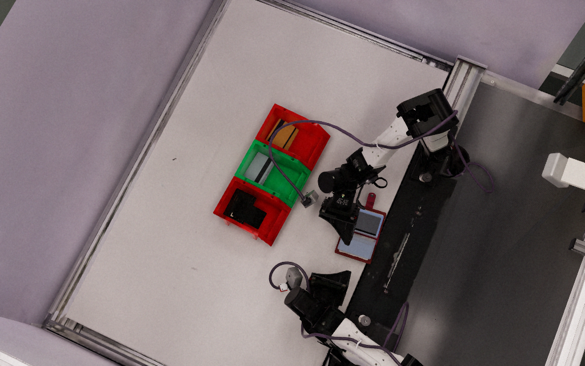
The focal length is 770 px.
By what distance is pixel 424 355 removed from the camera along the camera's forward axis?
2.061 m

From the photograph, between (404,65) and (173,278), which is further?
(404,65)

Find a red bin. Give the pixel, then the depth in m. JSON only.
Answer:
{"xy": [265, 200], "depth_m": 2.172}

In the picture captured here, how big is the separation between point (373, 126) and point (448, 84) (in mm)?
260

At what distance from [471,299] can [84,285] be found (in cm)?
106.8

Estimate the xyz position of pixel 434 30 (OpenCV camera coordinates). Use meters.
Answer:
(0.412, -0.444, 2.233)

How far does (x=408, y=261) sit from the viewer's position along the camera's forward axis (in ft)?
7.002

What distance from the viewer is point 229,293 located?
212.6cm

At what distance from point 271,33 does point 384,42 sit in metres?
0.346

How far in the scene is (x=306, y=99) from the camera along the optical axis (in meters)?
2.282

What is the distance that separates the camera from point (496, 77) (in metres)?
2.281

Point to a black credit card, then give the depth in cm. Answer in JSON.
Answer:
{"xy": [231, 208], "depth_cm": 218.0}

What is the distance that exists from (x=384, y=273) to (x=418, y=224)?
17.0 centimetres

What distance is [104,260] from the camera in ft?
7.096

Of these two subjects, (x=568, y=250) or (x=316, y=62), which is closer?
(x=568, y=250)

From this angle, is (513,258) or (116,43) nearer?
(116,43)

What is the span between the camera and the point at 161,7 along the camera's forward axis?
203.5 cm

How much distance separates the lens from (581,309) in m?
1.112

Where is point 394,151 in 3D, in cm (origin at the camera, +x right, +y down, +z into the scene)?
(25.4, -7.8, 191.6)

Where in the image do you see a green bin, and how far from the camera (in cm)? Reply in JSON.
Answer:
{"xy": [273, 180], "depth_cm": 221.0}
